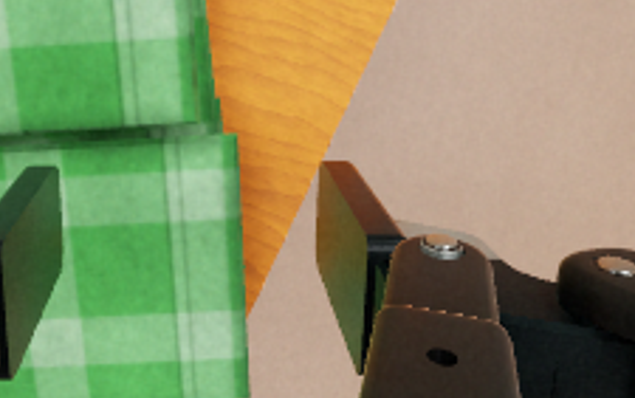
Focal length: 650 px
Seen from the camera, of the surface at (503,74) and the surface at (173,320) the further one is the surface at (503,74).
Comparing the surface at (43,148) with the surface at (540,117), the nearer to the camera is the surface at (43,148).
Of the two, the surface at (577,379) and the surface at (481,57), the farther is the surface at (481,57).
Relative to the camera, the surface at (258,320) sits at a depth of 30.4 centimetres.
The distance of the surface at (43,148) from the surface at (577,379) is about 12.1 centimetres.
